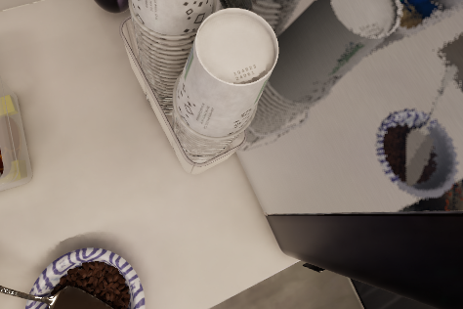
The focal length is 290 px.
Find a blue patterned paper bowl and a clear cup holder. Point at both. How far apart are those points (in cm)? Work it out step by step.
Blue patterned paper bowl: at (49, 282), depth: about 39.6 cm
Clear cup holder: at (129, 36), depth: about 46.4 cm
Gap in the image plane: about 36.3 cm
Depth gap = 46.4 - 39.6 = 6.8 cm
Straight-line distance = sqrt(gap in the image plane^2 + depth gap^2) = sqrt(36.3^2 + 6.8^2) = 36.9 cm
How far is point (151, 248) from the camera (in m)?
0.449
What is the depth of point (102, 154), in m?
0.478
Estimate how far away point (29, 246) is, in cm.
43.2
